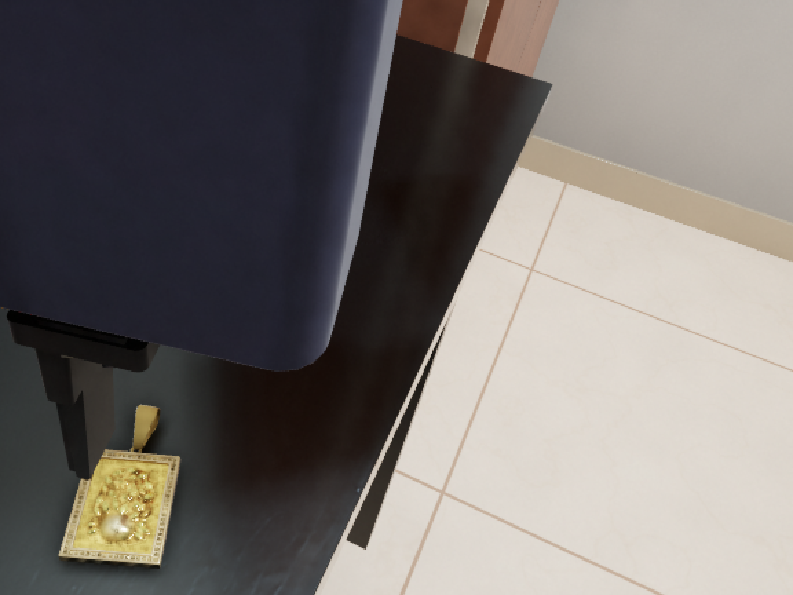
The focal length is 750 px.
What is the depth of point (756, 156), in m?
1.605
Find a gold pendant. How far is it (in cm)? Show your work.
Position in the image: (121, 521)
Endpoints: (109, 564), (139, 405)
Apparent span = sqrt((139 - 109)^2 + (564 - 405)^2) = 162 px
Real span ≈ 6.8 cm
Depth = focal length * real span / apparent span = 750 * 6.8 / 162 = 31.5 cm
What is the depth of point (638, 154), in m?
1.711
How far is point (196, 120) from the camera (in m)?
0.090
